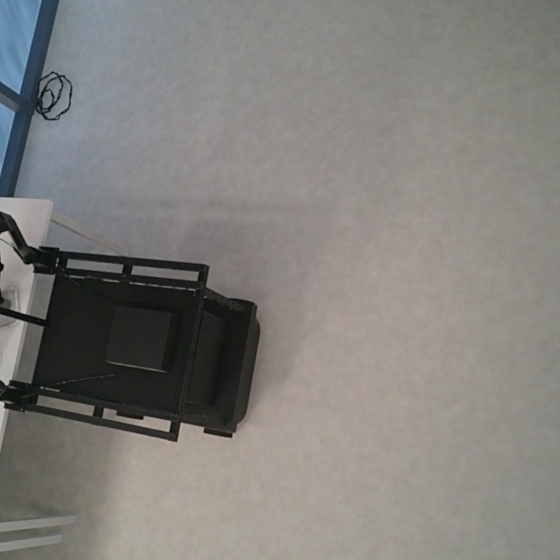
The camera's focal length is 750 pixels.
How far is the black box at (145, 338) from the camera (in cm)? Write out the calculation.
True span ≈ 26.9 cm
Edge pixels: (110, 332), (174, 343)
Apparent span = √((174 − 110)² + (343 − 332)²) = 65 px
Distance = focal length × true span ÷ apparent span = 750 × 26.9 ÷ 65 = 310.4 cm
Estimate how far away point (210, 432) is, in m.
3.473
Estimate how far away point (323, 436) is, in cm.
339.6
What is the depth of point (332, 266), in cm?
356.0
